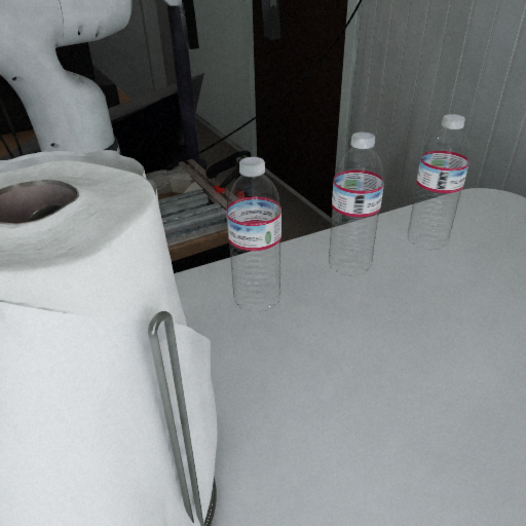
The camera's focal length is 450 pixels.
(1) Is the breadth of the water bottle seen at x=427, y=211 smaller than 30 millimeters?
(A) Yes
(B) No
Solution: (B) No
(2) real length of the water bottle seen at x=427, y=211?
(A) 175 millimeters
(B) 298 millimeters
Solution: (A) 175 millimeters
